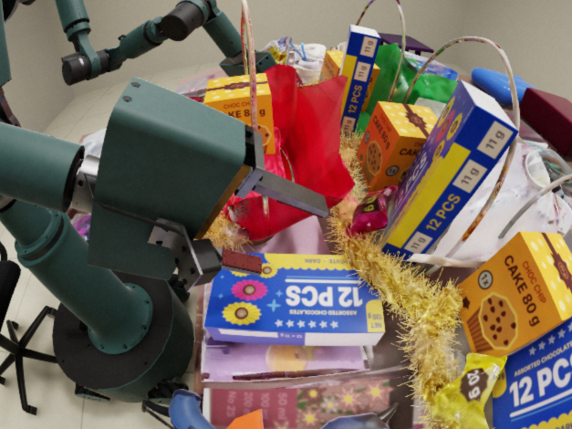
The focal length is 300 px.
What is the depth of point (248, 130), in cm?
16.6
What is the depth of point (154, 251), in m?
0.201
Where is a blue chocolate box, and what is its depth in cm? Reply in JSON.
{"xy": [292, 310], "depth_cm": 29.6}
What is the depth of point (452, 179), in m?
0.228
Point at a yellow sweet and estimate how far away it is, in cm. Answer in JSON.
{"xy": [475, 389], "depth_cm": 20.4}
